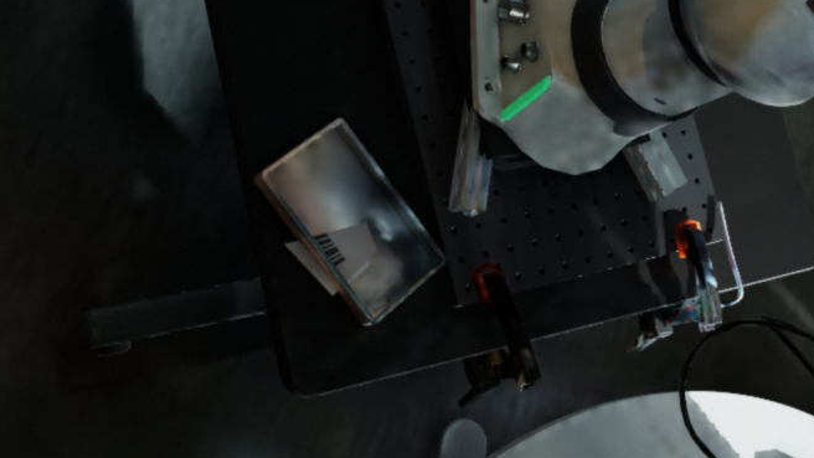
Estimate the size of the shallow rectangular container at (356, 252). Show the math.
Actual size ≈ 15.0 cm
Edges: (290, 150), (401, 300)
Apparent size = √((401 - 290)² + (300 - 150)²) = 187 px
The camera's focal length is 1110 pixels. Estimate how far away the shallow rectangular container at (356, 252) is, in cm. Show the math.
Depth = focal length × actual size / apparent size = 1110 × 15.0 / 187 = 89.0 cm
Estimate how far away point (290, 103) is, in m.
0.902
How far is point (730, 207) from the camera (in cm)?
113.1
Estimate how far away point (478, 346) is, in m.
0.939
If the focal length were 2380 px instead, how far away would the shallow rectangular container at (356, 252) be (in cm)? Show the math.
Depth = focal length × actual size / apparent size = 2380 × 15.0 / 187 = 190.9 cm
